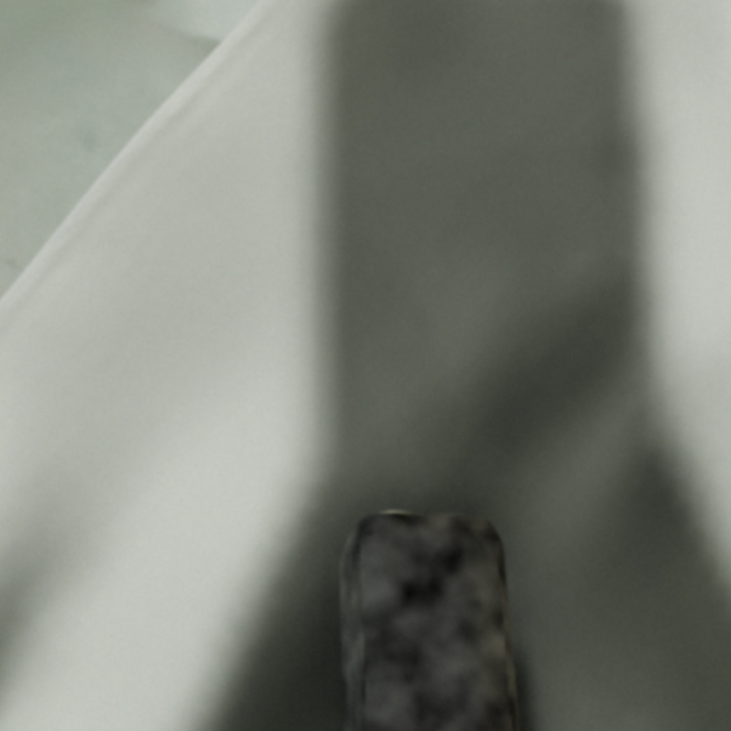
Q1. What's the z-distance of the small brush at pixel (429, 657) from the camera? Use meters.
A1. About 0.072 meters.

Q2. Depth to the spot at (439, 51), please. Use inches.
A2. About 4.5 inches.

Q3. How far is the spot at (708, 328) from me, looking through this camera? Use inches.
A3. About 4.0 inches.

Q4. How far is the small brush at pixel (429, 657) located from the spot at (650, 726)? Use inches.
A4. About 0.9 inches.

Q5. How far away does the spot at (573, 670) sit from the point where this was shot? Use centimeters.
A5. About 8.8 centimeters.

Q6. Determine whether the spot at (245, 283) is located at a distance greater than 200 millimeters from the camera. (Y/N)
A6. N.

